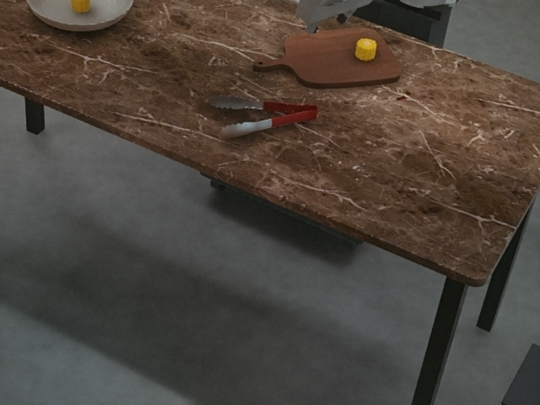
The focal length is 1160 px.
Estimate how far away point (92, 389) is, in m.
2.829
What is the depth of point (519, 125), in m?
2.559
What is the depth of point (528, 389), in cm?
294.6
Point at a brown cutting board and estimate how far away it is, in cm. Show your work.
Pixel: (329, 71)
Endpoints: (253, 66), (393, 54)
Apparent size = sqrt((393 - 253)^2 + (66 - 54)^2) = 141 px
True size: about 34.0 cm
Depth = focal length * true size / apparent size = 1160 * 34.0 / 141 = 279.7 cm
